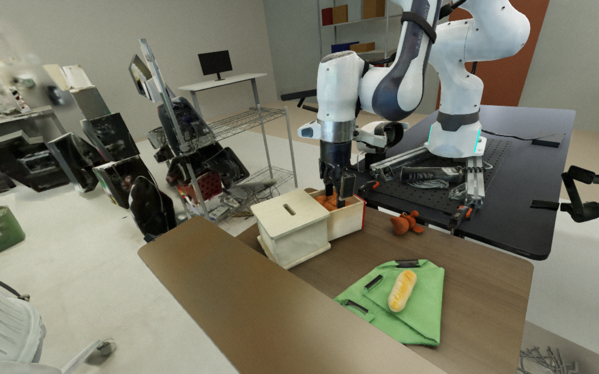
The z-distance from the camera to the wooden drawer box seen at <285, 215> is 606 mm.
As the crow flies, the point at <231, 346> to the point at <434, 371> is 247 mm.
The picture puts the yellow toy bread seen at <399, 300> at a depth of 466 mm.
